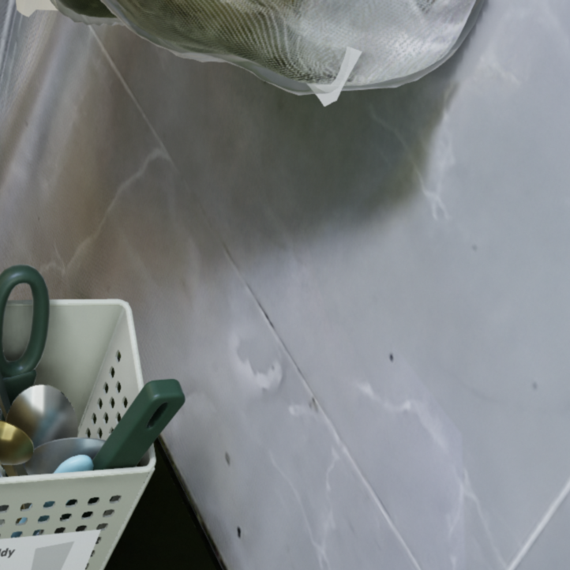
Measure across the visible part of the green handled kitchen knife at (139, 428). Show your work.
Actual span ≈ 1.9 cm
Opposite edges: (123, 415), (155, 440)
Apparent span = √((155 − 123)² + (440 − 415)²) = 41 px
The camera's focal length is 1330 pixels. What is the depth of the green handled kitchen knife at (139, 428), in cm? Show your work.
Depth = focal length × actual span ÷ apparent span = 1330 × 1.9 ÷ 41 = 61.6 cm
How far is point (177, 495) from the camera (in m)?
0.779
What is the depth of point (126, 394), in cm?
61.8
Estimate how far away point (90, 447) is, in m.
0.600
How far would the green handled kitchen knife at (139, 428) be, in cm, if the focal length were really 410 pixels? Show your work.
Depth = focal length × actual span ÷ apparent span = 410 × 1.9 ÷ 41 = 19.0 cm
